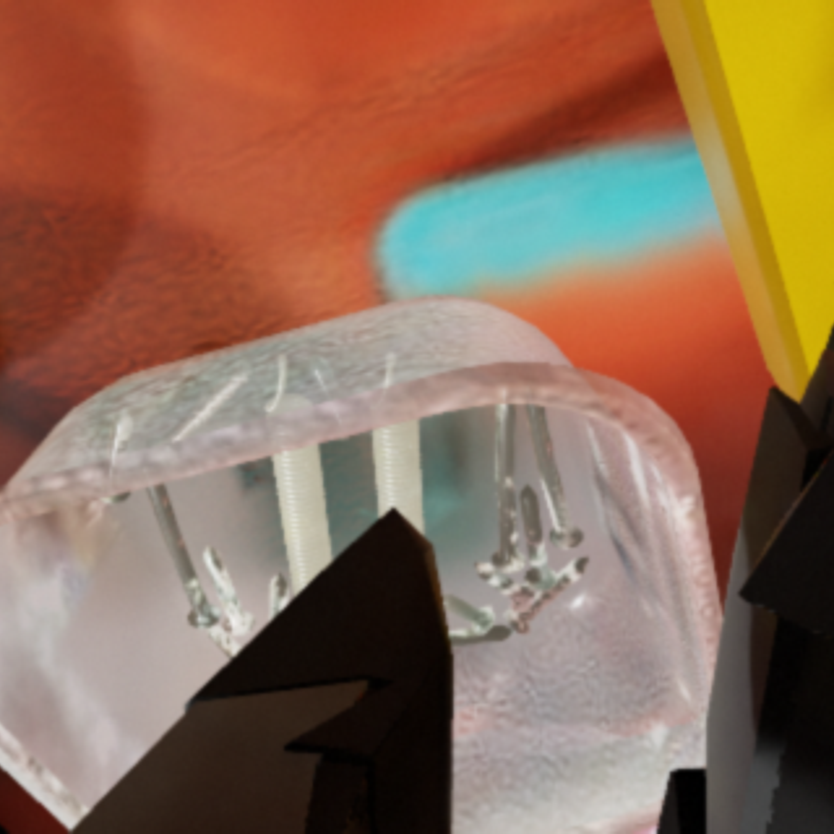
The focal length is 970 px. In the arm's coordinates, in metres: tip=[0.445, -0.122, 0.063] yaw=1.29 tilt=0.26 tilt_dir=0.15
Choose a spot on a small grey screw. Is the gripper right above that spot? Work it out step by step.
Small grey screw: at (556, 499)
Spot straight below the gripper: (449, 182)
Error right in the image ≈ 0.019 m
Error up in the image ≈ -0.063 m
Image right, in the arm's axes = (cos(yaw), sin(yaw)) = (cos(1.29), sin(1.29)) = (0.277, 0.961)
Image up, in the arm's axes = (-sin(yaw), cos(yaw)) = (-0.961, 0.277)
Move = error right · image right + error up · image up = 0.019 · (0.277, 0.961) + (-0.063) · (-0.961, 0.277) = (0.066, 0.001) m
New position = tip + move = (0.445, -0.122) + (0.066, 0.001) = (0.511, -0.121) m
Distance to move = √(0.066² + 0.001²) = 0.066 m
Lined up (within 0.02 m)? 0.066 ≥ 0.02, so no
